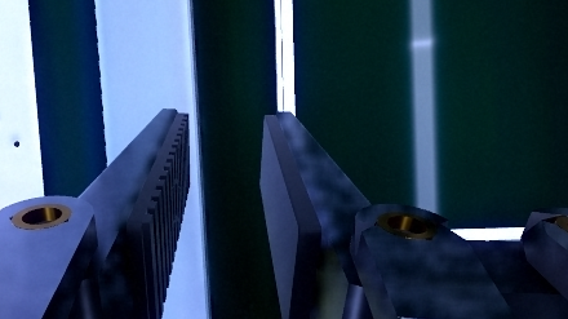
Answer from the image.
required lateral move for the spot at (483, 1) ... right
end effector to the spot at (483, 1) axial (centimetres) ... 8.5
